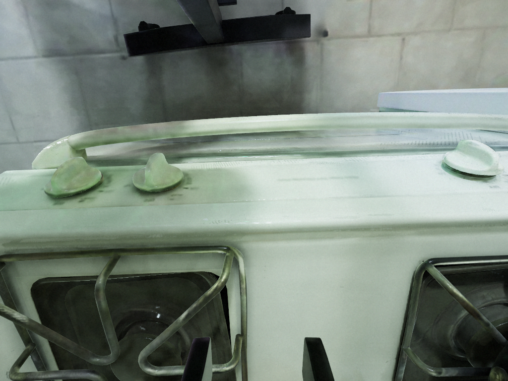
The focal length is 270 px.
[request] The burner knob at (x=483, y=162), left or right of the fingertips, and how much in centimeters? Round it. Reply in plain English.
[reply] About 23 centimeters right, I think.
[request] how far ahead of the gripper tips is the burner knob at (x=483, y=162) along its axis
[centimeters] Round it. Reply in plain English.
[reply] Something like 17 centimeters.
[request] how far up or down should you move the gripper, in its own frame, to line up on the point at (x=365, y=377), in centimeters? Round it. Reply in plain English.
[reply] The gripper should go 19 centimeters down.
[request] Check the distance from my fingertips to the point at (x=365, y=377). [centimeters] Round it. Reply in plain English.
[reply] Estimated at 27 centimeters.
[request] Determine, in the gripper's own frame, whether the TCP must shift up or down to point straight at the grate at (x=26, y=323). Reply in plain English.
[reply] Move down.
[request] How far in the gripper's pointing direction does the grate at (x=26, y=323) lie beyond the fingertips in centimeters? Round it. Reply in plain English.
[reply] The grate at (x=26, y=323): 8 centimeters.
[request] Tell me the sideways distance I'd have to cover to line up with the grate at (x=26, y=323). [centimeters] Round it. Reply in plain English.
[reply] Maybe 18 centimeters left.
